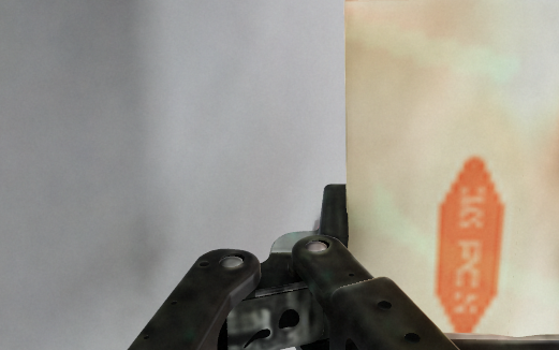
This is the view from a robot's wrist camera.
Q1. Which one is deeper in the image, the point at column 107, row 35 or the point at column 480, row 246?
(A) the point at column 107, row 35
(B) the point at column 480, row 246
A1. A

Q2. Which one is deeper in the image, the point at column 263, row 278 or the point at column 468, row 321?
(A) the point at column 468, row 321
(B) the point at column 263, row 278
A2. A

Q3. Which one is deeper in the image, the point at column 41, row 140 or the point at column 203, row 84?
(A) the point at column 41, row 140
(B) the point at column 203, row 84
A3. B

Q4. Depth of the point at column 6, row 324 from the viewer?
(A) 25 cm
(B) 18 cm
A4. B

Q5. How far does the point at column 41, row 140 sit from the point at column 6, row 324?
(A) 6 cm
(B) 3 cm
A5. A

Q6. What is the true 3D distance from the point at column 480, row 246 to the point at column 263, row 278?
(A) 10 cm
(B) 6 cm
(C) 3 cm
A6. B

